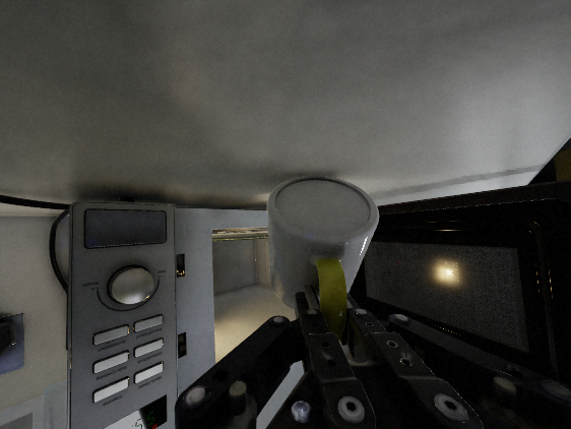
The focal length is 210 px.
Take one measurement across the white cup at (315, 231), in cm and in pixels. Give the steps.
Real size ≈ 12.1 cm
Opposite edges: (291, 308), (333, 177)
Apparent size = √((333 - 291)² + (308 - 177)²) = 138 px
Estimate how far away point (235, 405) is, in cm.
6.5
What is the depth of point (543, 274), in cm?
19.9
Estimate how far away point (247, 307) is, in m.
0.454
